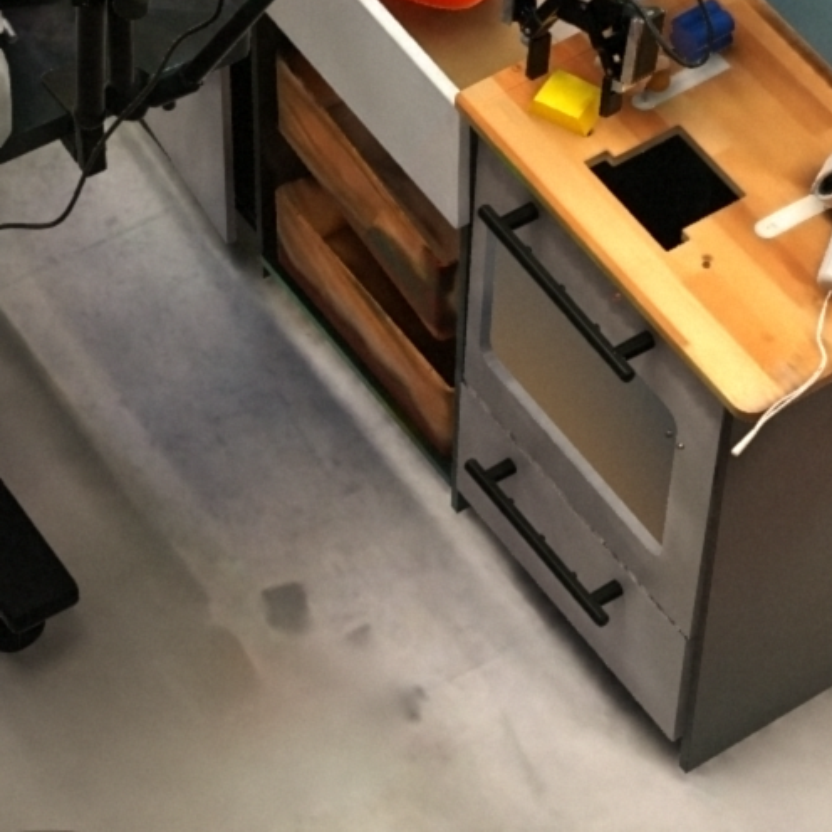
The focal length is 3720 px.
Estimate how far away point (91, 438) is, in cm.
351.2
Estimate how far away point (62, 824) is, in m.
3.247
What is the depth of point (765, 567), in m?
3.117
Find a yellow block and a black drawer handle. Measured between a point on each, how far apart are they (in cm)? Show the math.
Yellow block: at (574, 94), depth ≈ 300.6 cm
Black drawer handle: at (603, 614), depth ≈ 319.1 cm
Gap across the image ≈ 43.7 cm
Depth gap = 319.1 − 300.6 = 18.5 cm
Total distance = √(gap across the image² + depth gap²) = √(43.7² + 18.5²) = 47.5 cm
